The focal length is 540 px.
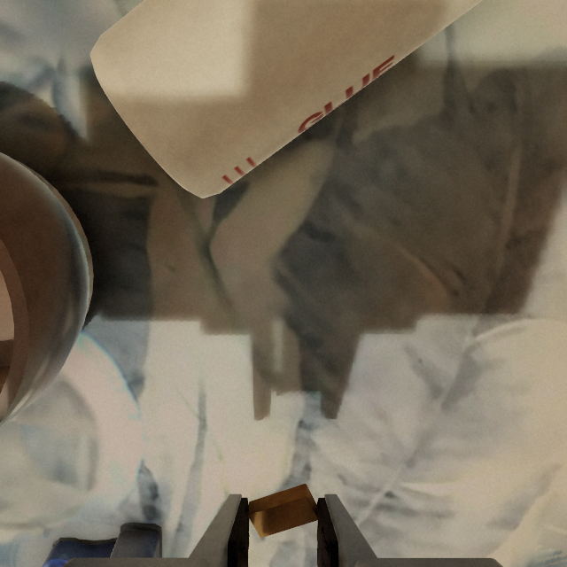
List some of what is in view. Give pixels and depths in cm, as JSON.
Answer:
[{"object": "small tan wooden block", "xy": [290, 504], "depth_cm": 16.5}]

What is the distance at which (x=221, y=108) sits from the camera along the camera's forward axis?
153 mm

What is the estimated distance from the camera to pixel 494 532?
256 mm

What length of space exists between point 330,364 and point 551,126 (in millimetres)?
131

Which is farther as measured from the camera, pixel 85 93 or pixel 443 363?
pixel 443 363

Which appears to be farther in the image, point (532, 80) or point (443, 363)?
point (443, 363)

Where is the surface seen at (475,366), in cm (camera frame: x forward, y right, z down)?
(23.6, 8.4, 3.6)

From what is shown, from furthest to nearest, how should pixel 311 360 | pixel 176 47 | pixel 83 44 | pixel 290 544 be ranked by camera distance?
pixel 290 544 > pixel 311 360 > pixel 83 44 > pixel 176 47

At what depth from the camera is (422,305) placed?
0.23 m

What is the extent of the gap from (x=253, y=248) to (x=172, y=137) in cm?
7.6

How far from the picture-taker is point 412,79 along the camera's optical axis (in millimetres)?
208

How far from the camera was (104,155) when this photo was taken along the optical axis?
0.21 meters

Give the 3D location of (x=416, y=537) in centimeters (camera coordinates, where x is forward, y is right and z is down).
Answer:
(25.5, 6.3, 12.0)

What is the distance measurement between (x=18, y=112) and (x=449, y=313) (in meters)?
0.19

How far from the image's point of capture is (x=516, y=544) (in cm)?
25.7

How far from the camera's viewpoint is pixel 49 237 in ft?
0.54

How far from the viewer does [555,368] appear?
237 millimetres

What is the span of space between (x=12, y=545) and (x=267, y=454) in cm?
12.8
